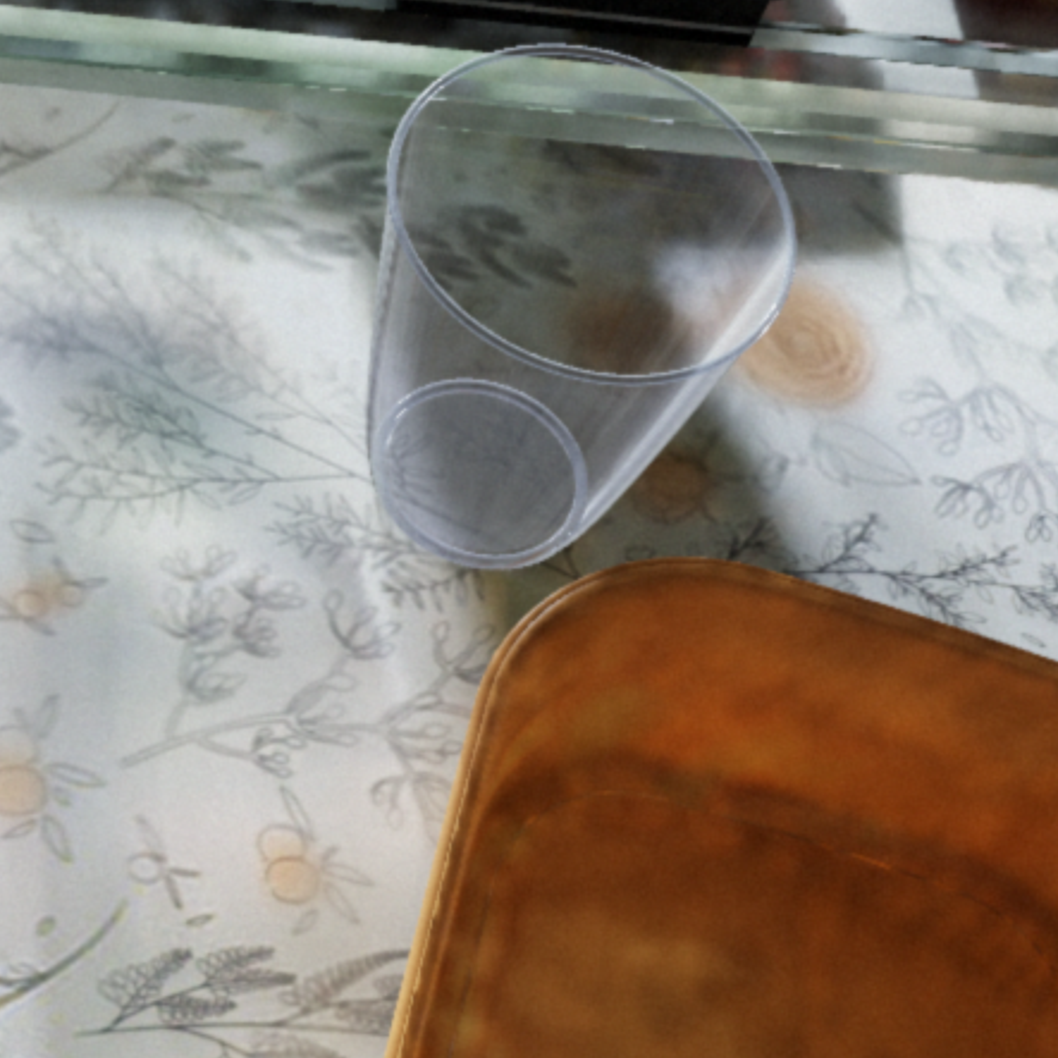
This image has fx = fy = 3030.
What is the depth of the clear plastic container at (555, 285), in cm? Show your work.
Physical size ≈ 10.3 cm
Edge pixels: (370, 467), (700, 90)
Size in pixels = √((700 - 370)² + (467 - 90)²) = 501 px
Depth = focal length × physical size / size in pixels = 3030 × 10.3 / 501 = 62.3 cm
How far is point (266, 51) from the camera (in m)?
0.72
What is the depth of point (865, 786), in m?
0.62
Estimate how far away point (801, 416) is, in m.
0.69
